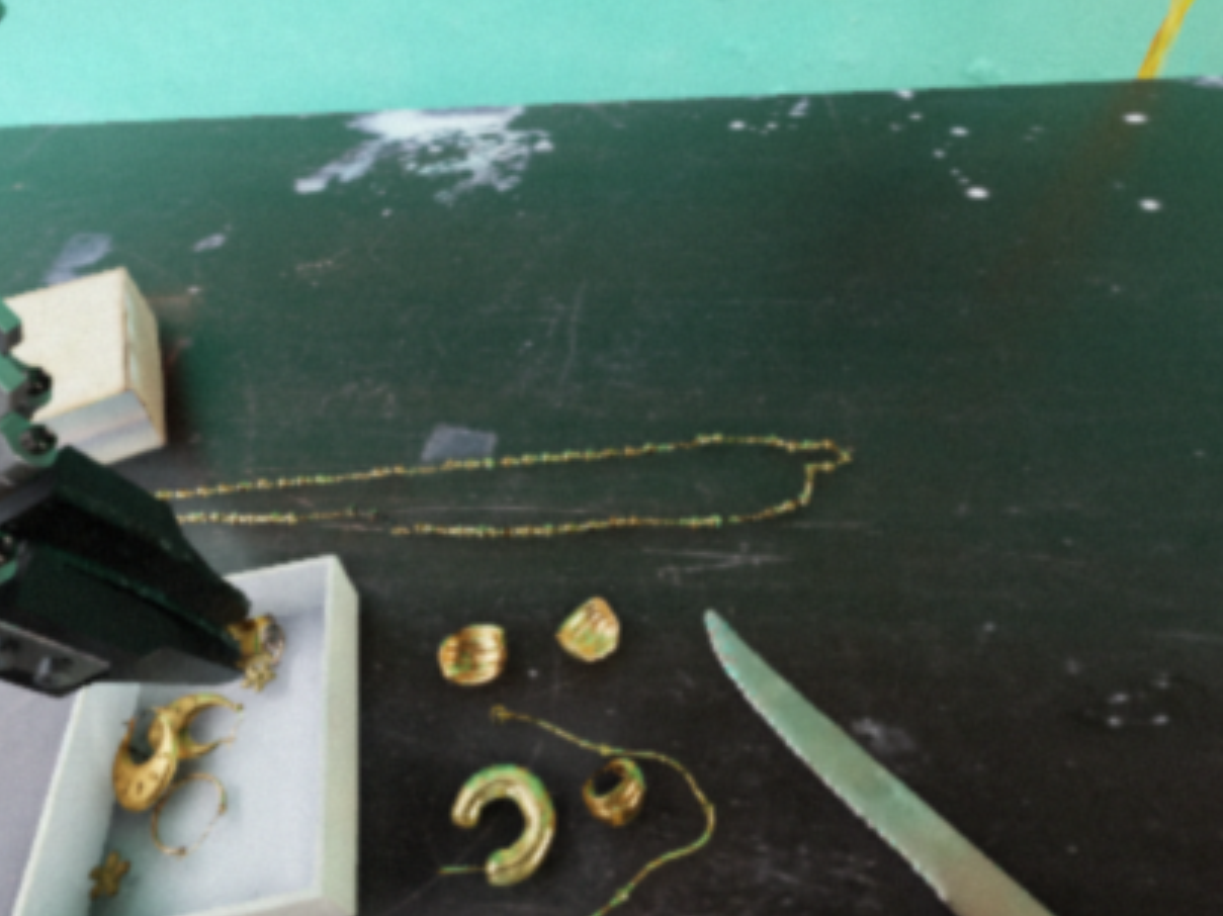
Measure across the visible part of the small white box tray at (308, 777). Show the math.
Real size ≈ 7.0 cm
Edge pixels: (52, 777), (357, 777)
Apparent size = 357 - 52 = 305 px
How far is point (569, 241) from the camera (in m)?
0.36
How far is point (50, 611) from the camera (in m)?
0.12
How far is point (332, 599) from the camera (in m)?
0.20
